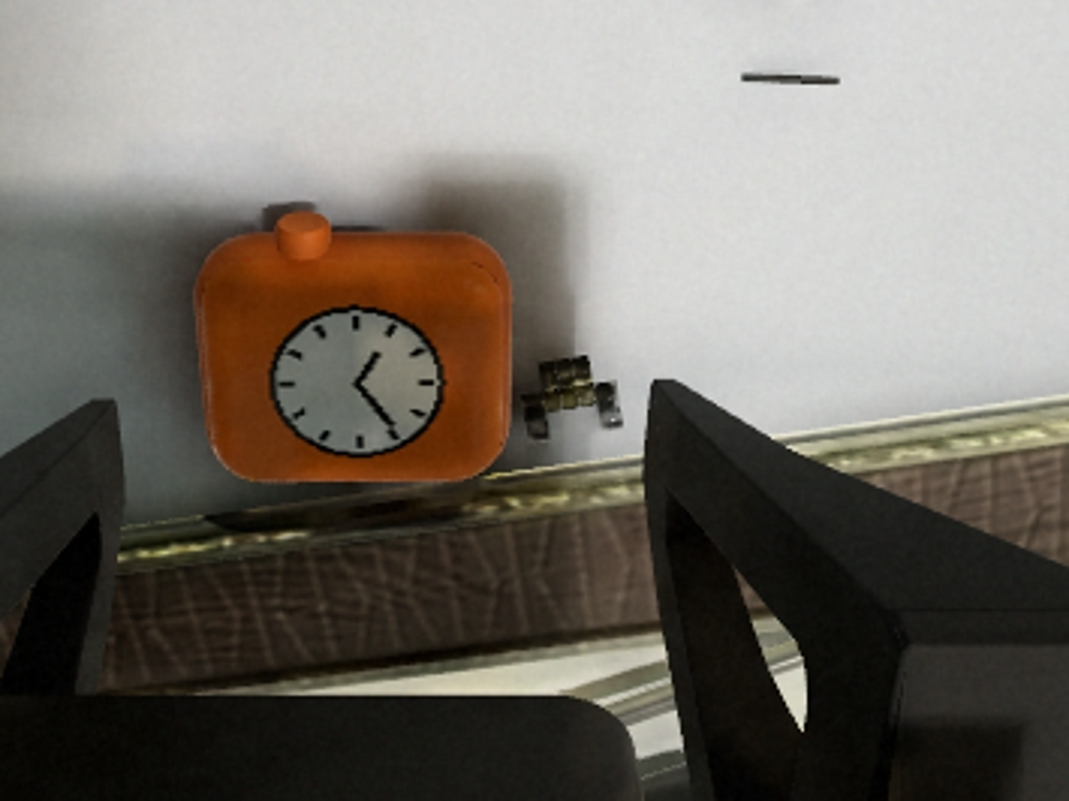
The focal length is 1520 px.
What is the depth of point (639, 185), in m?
0.195
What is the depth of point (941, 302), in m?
0.202
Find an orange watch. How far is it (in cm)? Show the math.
Location: (383, 332)
Endpoints: (199, 346), (511, 346)
Apparent span = 511 - 199 = 312 px
Actual span ≈ 4.0 cm
Distance = focal length · actual span / apparent span = 1520 · 4.0 / 312 = 19.5 cm
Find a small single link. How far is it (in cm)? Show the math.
Location: (579, 383)
Endpoints: (521, 404), (616, 391)
Apparent span = √((616 - 521)² + (404 - 391)²) = 96 px
Actual span ≈ 1.3 cm
Distance = focal length · actual span / apparent span = 1520 · 1.3 / 96 = 20.6 cm
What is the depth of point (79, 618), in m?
0.162
